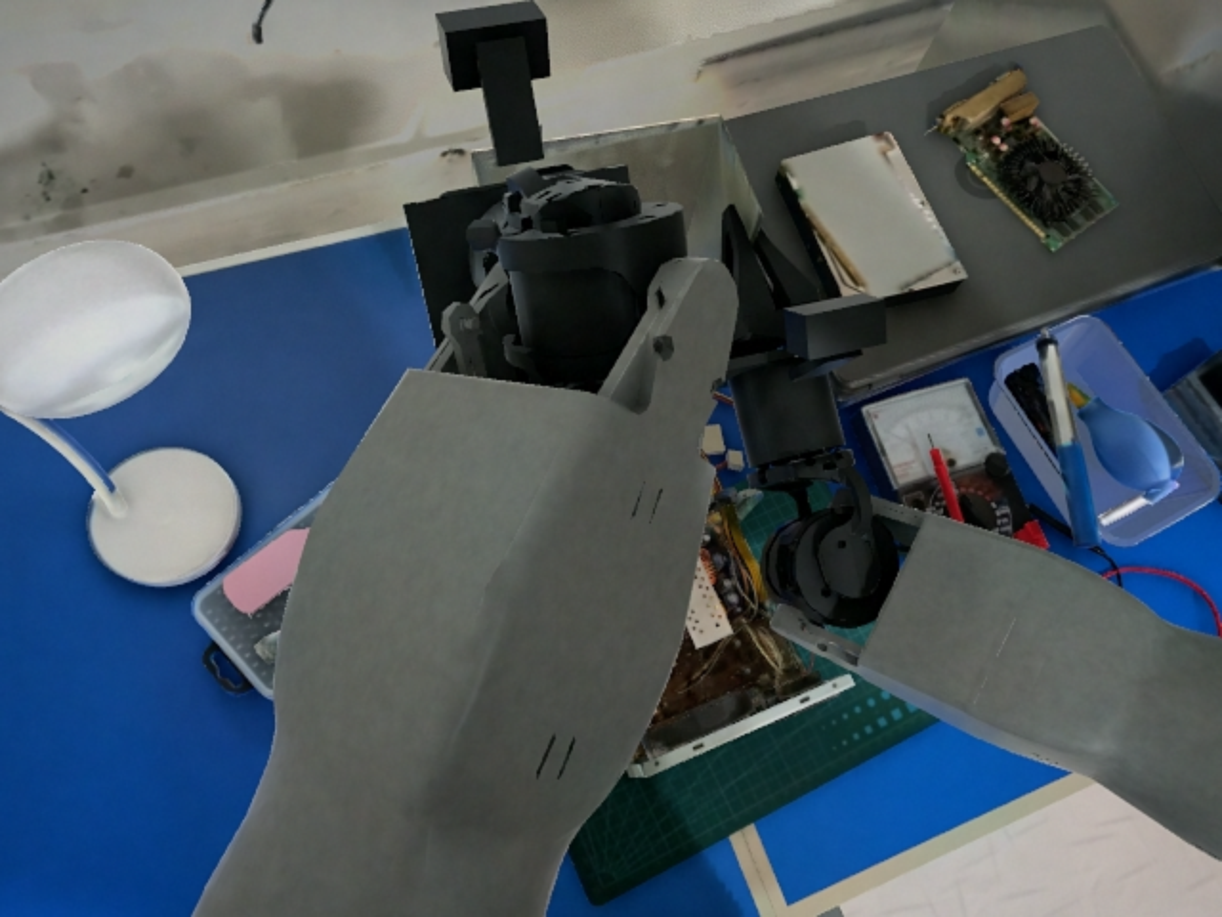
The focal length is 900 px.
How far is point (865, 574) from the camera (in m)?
0.484
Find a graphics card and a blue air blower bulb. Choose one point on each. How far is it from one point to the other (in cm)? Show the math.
Graphics card: pixel (1032, 170), depth ≈ 74.4 cm
Blue air blower bulb: pixel (1138, 440), depth ≈ 68.7 cm
Gap across the image ≈ 23.1 cm
Depth gap = 74.4 - 68.7 = 5.7 cm
Distance = sqrt(gap across the image^2 + depth gap^2) = sqrt(23.1^2 + 5.7^2) = 23.8 cm
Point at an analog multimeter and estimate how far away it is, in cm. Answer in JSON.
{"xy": [969, 449], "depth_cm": 69.2}
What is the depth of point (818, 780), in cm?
62.4
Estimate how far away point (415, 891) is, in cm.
22.7
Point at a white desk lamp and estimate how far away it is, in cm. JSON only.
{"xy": [77, 310], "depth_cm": 43.3}
